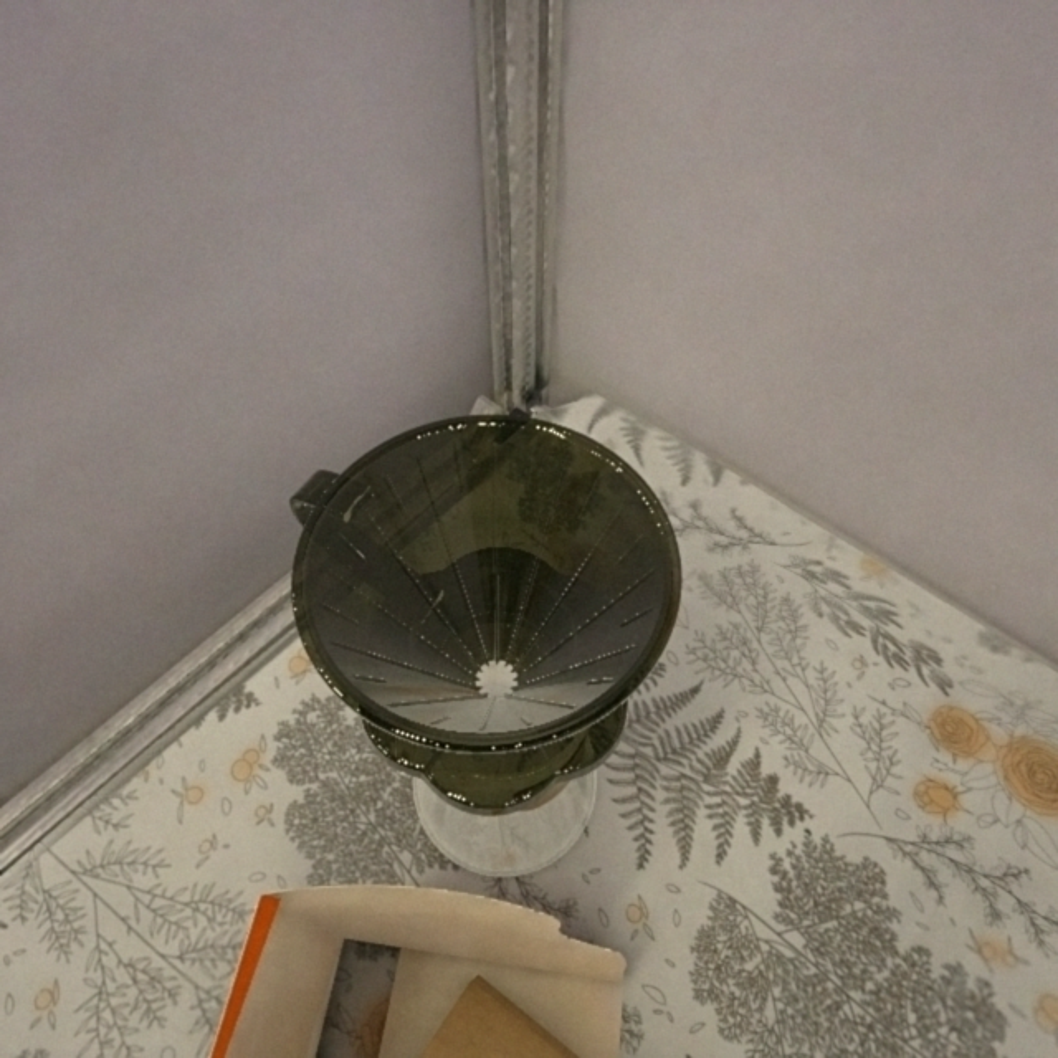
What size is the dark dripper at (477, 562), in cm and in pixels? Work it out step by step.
Physical size ~ 12.3 cm
Endpoints: (416, 426), (574, 778)
Size in the image = sqrt((574 - 416)**2 + (778 - 426)**2) = 386 px
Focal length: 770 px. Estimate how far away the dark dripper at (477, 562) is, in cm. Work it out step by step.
Depth = focal length * physical size / size in the image = 770 * 12.3 / 386 = 24.5 cm
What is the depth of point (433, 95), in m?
0.376
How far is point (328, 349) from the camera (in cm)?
42.2
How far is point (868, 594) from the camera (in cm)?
44.5
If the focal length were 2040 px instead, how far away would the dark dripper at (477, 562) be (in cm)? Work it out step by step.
Depth = focal length * physical size / size in the image = 2040 * 12.3 / 386 = 65.0 cm
